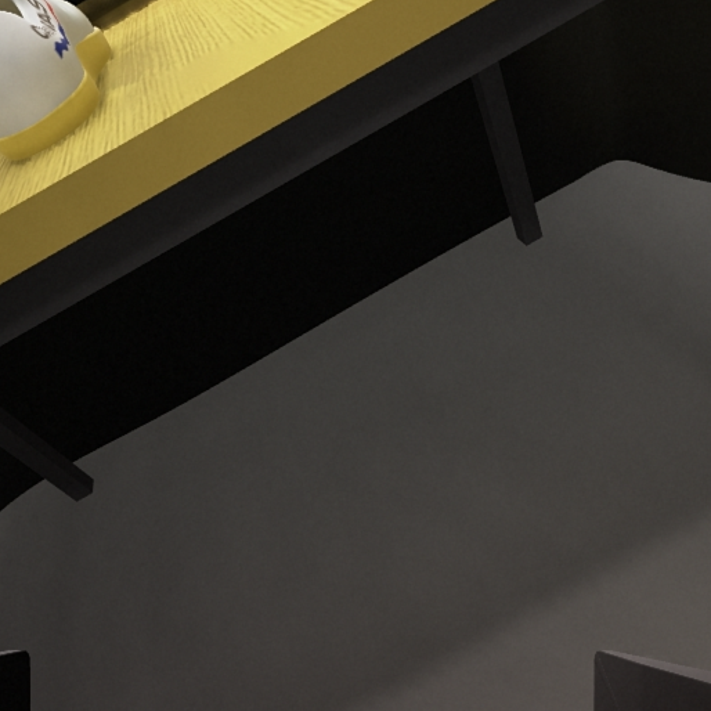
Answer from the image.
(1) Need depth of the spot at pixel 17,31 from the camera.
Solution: 11in
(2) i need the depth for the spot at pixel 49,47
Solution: 12in
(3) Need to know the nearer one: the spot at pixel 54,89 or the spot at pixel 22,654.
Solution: the spot at pixel 22,654
